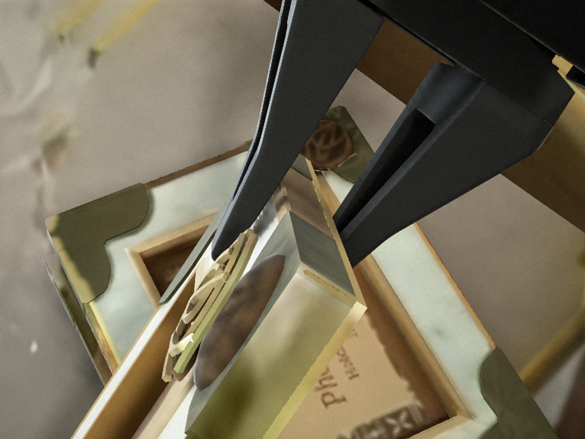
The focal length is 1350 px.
Operator: Find the distance between the surface at (318, 292) and the camera. Answer in m. No need to be exact.
Robot: 0.26
Operator: Work out how far the surface at (531, 408) is from the camera's viewpoint. Answer in m. No need to be exact.
Robot: 0.65
Operator: What's the distance to the surface at (285, 235) from the camera position? Answer in m. No need to be exact.
Robot: 0.29
Operator: How far away does the surface at (212, 189) sit from the point where this was shot? Answer in m. No need to be exact.
Robot: 0.72
Operator: how far away is the surface at (310, 203) from the camera in this shot
Answer in m. No need to be exact.
Robot: 0.35
Operator: I need to know which is nearer the camera, the surface at (212, 418) or the surface at (383, 386).
Robot: surface at (212, 418)
Operator: How far off is the surface at (383, 386) from the surface at (212, 189)? Answer in m. No need to be exact.
Robot: 0.14
Operator: How far from the surface at (531, 408) is the surface at (212, 418)? Answer in m. No need to be exact.
Robot: 0.42
